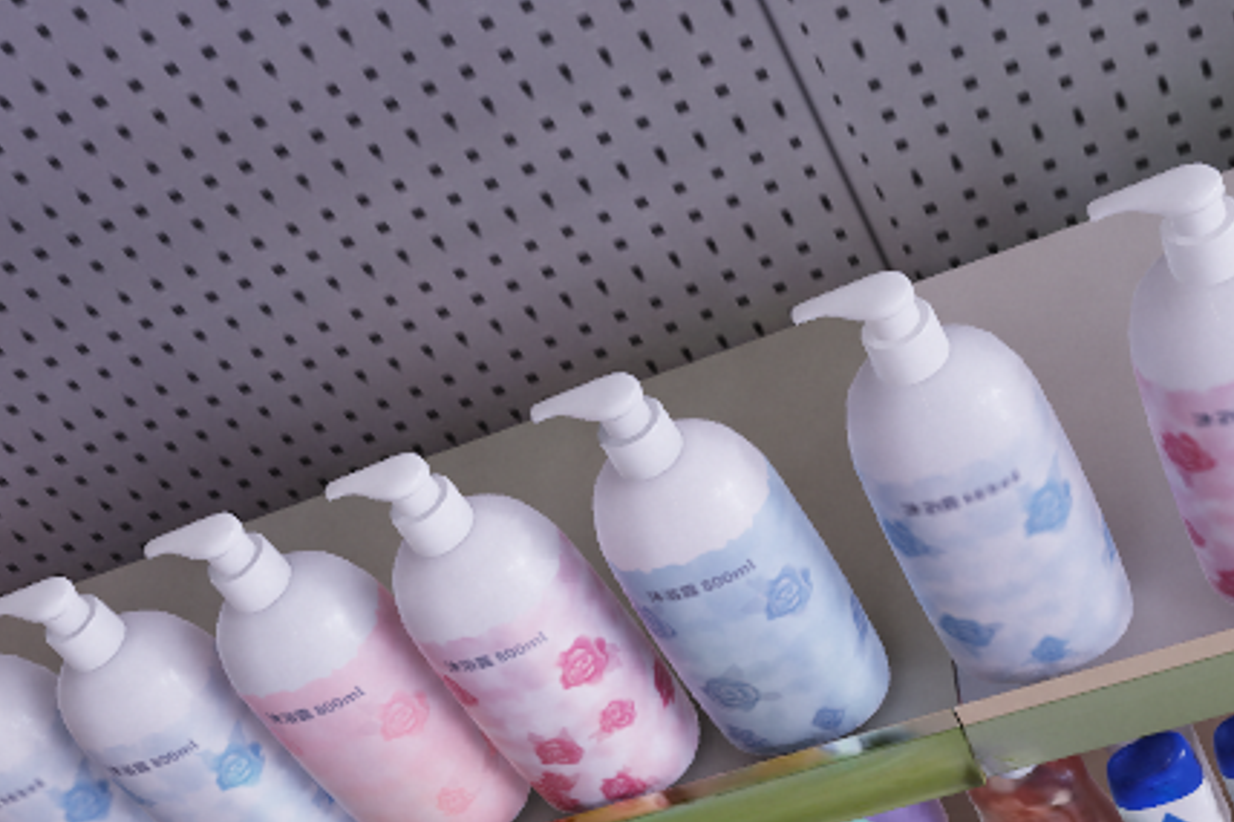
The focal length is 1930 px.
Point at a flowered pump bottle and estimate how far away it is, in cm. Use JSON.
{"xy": [935, 416], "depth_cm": 84.2}
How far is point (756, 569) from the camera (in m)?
0.90
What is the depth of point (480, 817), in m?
1.04
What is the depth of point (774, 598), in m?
0.92
